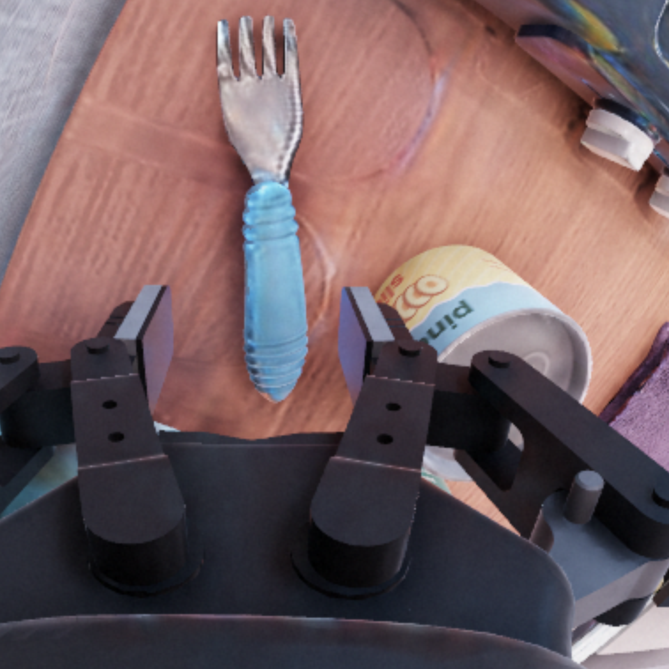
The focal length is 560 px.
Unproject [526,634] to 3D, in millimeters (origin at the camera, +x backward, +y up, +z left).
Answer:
(-56, -35, -22)

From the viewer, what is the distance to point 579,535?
79 mm

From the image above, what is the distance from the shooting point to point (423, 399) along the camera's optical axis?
0.300ft

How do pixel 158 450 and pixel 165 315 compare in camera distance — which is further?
pixel 165 315

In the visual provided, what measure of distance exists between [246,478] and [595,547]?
54 millimetres

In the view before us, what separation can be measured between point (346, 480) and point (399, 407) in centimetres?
2.4

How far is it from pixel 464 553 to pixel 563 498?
0.093ft

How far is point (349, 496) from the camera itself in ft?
0.216

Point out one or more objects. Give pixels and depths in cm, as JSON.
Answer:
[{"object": "fork", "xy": [271, 246], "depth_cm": 17.3}]

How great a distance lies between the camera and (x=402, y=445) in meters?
0.080

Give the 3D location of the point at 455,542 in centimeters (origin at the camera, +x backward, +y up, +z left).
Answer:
(-7.0, -2.8, -1.6)

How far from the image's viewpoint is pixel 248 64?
0.514 ft

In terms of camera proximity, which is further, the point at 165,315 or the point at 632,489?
the point at 165,315

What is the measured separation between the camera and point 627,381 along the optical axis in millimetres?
260

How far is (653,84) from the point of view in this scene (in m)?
0.144

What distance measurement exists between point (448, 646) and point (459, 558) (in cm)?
3.9

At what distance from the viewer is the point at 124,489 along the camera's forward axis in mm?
63

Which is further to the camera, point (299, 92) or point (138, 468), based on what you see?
point (299, 92)
